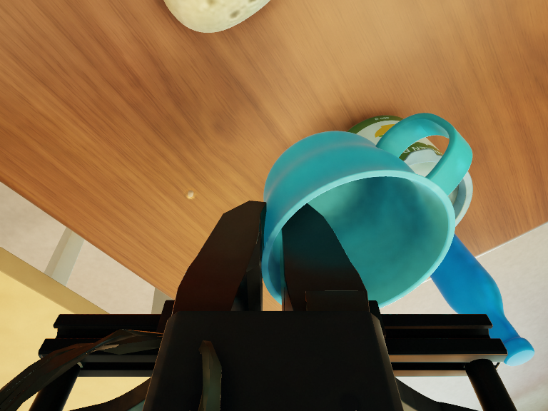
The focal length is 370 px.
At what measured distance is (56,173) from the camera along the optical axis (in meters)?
0.211

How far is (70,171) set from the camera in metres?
0.212

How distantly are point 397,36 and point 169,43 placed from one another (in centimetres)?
11.9

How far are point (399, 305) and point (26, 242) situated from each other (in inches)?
53.37

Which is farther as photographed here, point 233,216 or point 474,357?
point 233,216

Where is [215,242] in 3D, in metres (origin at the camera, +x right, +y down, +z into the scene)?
(-0.014, 0.009, 0.089)

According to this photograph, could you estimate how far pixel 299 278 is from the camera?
8.5cm

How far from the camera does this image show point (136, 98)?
0.636 feet

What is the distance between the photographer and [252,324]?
0.149 feet

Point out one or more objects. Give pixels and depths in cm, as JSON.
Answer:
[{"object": "turquoise cup", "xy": [382, 203], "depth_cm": 13.8}]

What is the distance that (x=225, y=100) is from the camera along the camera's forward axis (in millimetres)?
202

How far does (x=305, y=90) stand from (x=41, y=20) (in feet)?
0.430

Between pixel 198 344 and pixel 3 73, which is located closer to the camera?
pixel 198 344

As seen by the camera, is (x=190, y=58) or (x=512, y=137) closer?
(x=190, y=58)

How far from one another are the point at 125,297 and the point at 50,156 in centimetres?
116.7

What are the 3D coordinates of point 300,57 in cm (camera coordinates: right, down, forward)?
(1.4, -7.9, 19.4)

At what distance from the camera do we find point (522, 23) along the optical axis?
0.661 ft

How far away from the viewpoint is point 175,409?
0.037 meters
